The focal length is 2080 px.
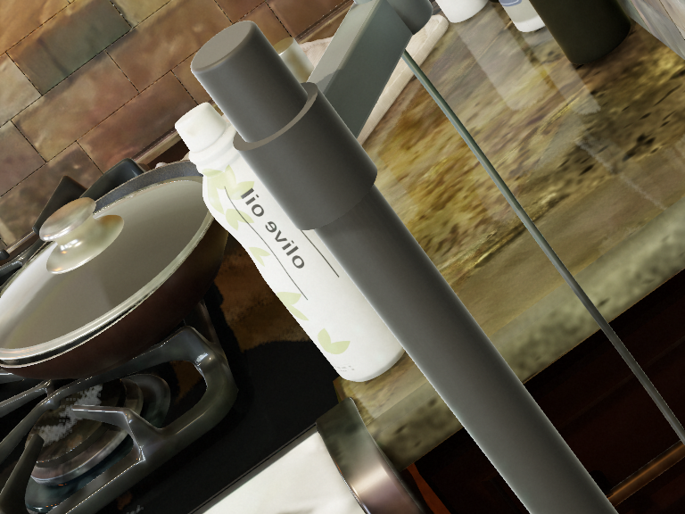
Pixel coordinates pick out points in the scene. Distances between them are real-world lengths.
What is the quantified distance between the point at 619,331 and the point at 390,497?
18.2 cm

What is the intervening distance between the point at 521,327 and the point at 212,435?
23.3cm

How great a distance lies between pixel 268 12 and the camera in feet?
5.873

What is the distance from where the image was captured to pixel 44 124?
1.786 m

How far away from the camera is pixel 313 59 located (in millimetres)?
1718

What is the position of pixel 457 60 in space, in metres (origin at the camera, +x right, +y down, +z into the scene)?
(0.086, -0.148, 1.573)

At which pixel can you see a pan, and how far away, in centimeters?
(170, 294), 132.9 centimeters

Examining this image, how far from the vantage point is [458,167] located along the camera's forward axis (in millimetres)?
1431

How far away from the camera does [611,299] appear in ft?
4.029

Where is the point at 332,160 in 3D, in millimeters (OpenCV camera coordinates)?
(-4, -39, 838)

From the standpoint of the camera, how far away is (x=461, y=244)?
4.408 ft

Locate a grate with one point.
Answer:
[194,335]

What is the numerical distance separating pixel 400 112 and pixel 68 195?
0.306 meters

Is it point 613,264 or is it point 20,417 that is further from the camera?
point 20,417

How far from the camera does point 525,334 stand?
4.022ft

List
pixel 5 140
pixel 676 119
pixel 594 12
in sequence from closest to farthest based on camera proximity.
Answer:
1. pixel 676 119
2. pixel 594 12
3. pixel 5 140

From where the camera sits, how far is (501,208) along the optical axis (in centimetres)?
134.9

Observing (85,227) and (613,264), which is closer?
(613,264)

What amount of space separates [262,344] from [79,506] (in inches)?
6.67
